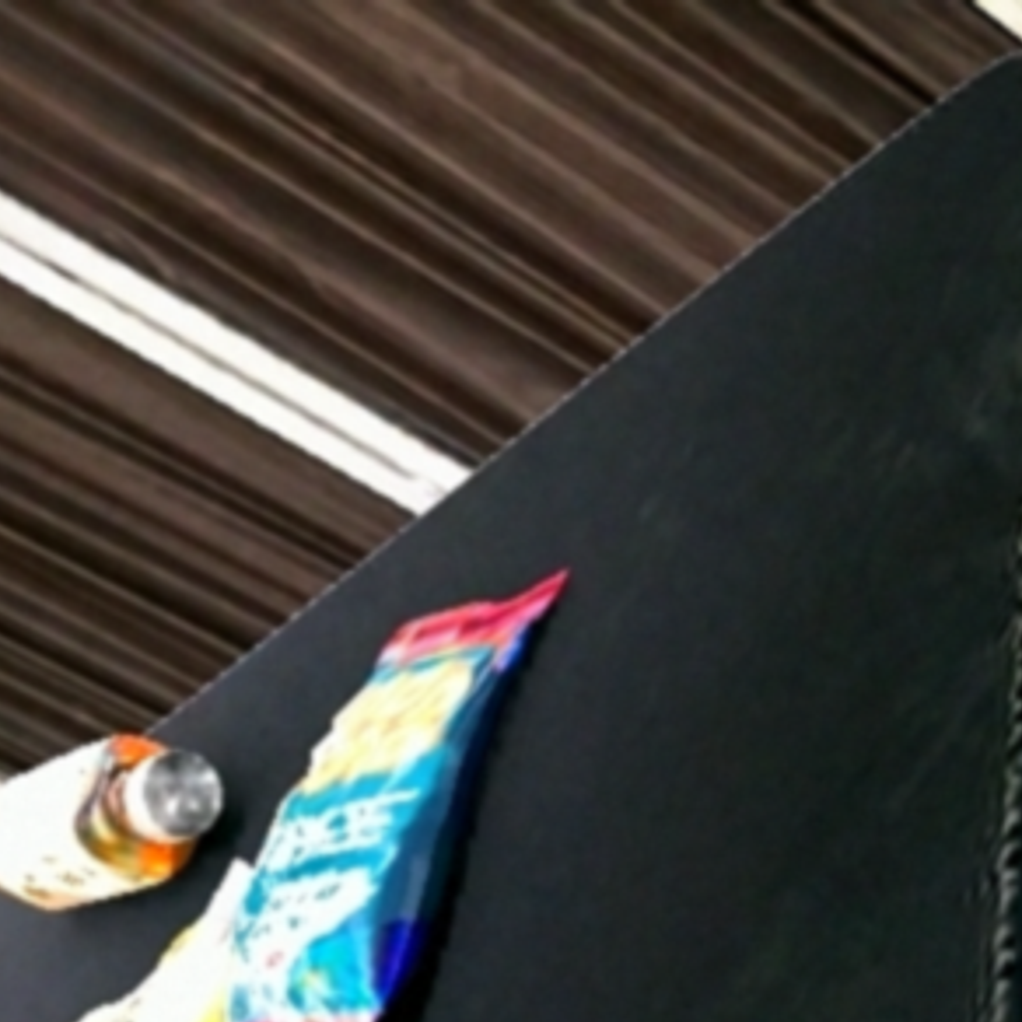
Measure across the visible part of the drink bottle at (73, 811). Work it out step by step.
Real size ≈ 6.9 cm
Edge pixels: (57, 759), (101, 898)
Size in pixels = √((101 − 57)² + (898 − 759)²) = 146 px
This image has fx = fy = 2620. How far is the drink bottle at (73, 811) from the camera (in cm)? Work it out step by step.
Distance = focal length × real size ÷ size in pixels = 2620 × 6.9 ÷ 146 = 123.8 cm
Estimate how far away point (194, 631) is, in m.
2.01
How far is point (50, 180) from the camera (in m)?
1.70
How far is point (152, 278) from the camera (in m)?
1.75
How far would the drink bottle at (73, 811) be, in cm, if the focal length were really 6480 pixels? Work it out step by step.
Distance = focal length × real size ÷ size in pixels = 6480 × 6.9 ÷ 146 = 306.2 cm
